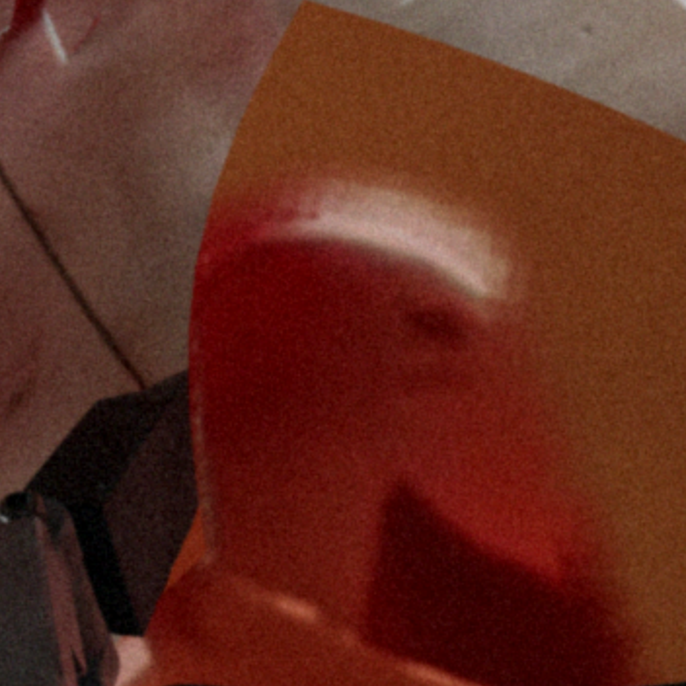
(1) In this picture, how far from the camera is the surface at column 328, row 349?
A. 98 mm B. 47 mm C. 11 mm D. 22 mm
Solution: A. 98 mm
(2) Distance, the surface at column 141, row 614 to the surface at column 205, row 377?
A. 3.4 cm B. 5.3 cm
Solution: A. 3.4 cm
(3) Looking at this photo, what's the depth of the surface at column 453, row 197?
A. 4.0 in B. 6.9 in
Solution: A. 4.0 in
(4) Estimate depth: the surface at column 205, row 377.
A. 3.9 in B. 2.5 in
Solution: A. 3.9 in
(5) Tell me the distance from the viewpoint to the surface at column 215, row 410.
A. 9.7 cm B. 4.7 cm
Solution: A. 9.7 cm
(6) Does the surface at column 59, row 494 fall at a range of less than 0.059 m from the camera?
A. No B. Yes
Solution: A. No
